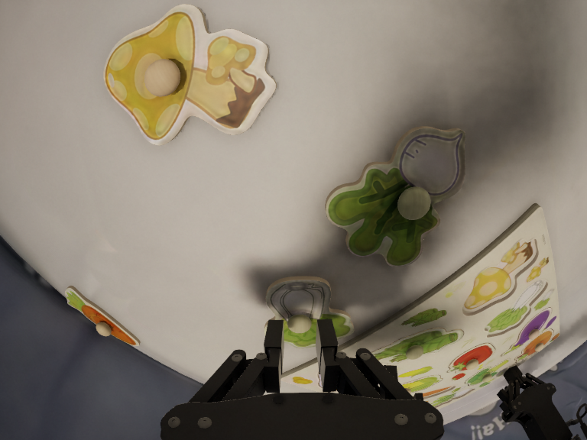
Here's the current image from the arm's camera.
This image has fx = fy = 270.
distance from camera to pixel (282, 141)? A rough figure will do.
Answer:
9 centimeters or so.
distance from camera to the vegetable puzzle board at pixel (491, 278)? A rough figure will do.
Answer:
13 centimeters or so.
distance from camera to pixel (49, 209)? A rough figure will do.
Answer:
11 centimeters or so.
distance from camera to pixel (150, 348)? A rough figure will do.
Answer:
18 centimeters or so.
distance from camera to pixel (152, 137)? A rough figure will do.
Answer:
9 centimeters or so.
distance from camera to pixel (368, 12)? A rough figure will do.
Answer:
7 centimeters or so.
